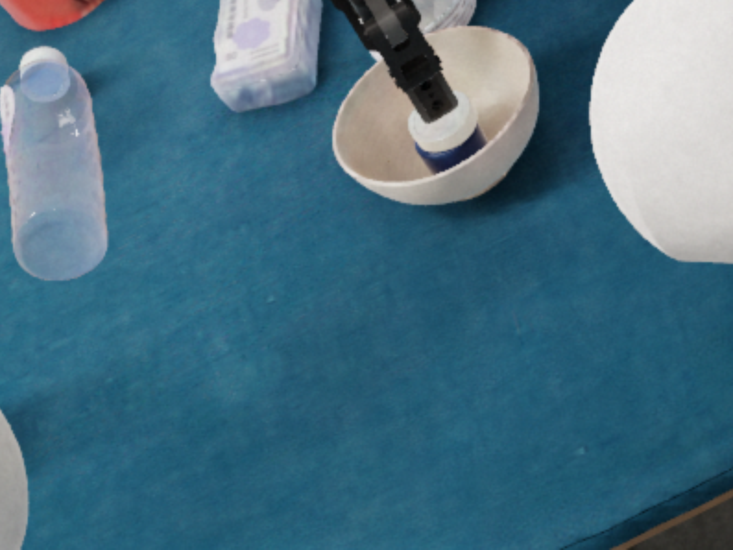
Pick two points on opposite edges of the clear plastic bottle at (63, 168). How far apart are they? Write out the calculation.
Real size ≈ 5.5 cm
Opposite edges: (9, 174), (101, 164)
Size in pixels = √((101 − 9)² + (174 − 164)²) = 93 px
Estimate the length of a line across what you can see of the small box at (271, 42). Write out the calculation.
Real size ≈ 6.4 cm
Opposite edges: (214, 37), (317, 47)
Size in pixels = √((317 − 214)² + (47 − 37)²) = 103 px
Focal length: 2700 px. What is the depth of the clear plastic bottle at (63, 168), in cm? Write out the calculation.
Depth = focal length × real size ÷ size in pixels = 2700 × 5.5 ÷ 93 = 159.7 cm
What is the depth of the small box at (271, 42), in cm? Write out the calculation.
Depth = focal length × real size ÷ size in pixels = 2700 × 6.4 ÷ 103 = 167.8 cm
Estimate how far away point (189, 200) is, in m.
1.613
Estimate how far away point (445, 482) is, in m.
1.370
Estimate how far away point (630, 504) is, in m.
1.312
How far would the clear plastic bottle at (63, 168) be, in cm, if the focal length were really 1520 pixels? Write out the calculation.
Depth = focal length × real size ÷ size in pixels = 1520 × 5.5 ÷ 93 = 89.9 cm
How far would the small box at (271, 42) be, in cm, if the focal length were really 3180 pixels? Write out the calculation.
Depth = focal length × real size ÷ size in pixels = 3180 × 6.4 ÷ 103 = 197.6 cm
